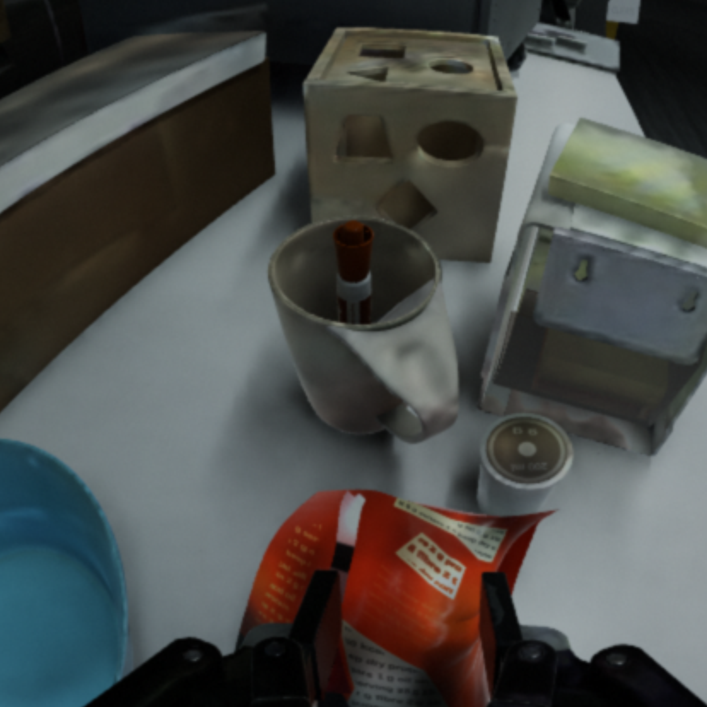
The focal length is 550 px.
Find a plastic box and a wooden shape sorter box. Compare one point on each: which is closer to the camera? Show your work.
Plastic box: pixel (670, 328), depth: about 24.1 cm
Wooden shape sorter box: pixel (385, 173), depth: about 37.7 cm
Depths: 24.1 < 37.7
Closer to the camera: plastic box
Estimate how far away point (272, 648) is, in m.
0.105
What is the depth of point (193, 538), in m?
0.255
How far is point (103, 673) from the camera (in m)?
0.193
